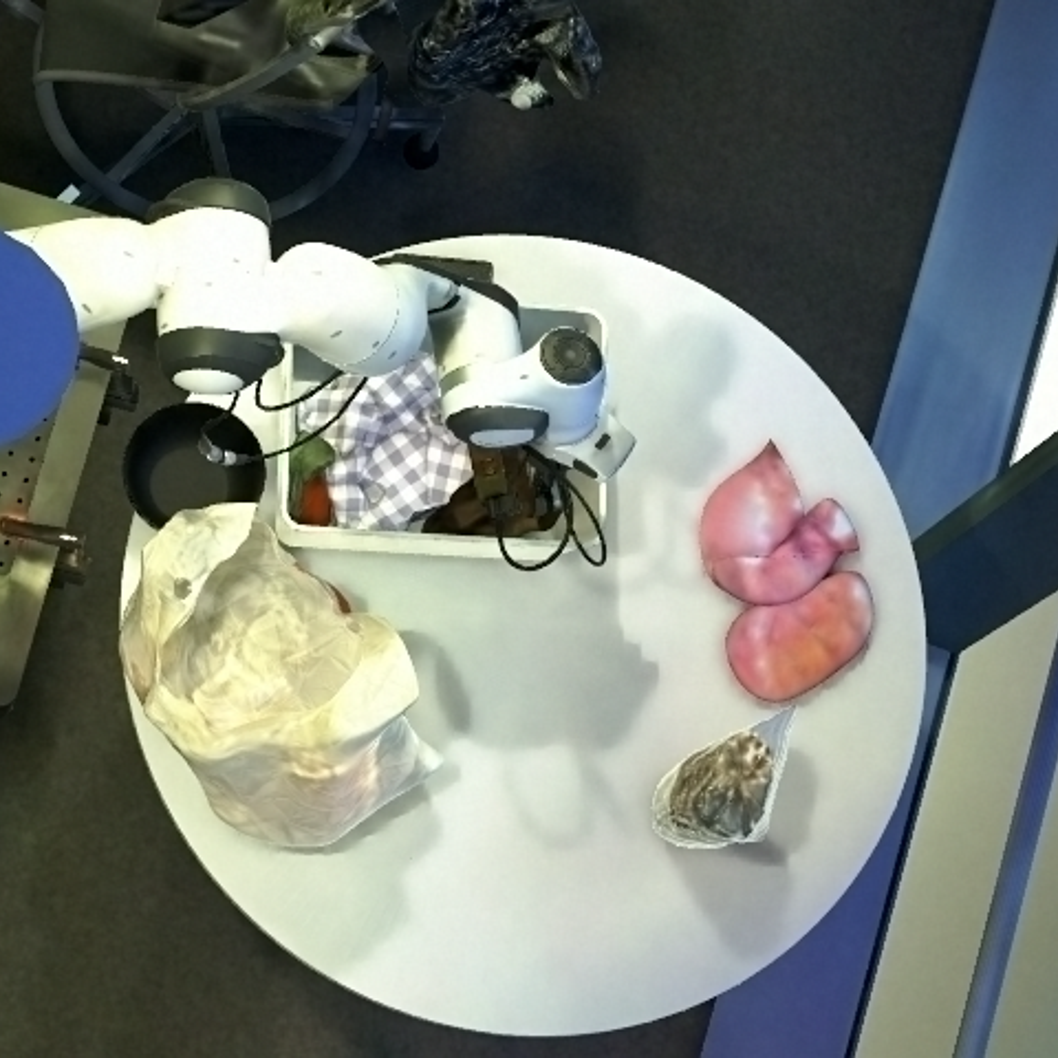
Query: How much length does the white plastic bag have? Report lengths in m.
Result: Around 0.40 m.
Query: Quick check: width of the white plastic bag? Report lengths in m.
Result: Around 0.27 m.
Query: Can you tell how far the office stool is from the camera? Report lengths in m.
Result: Around 3.72 m.
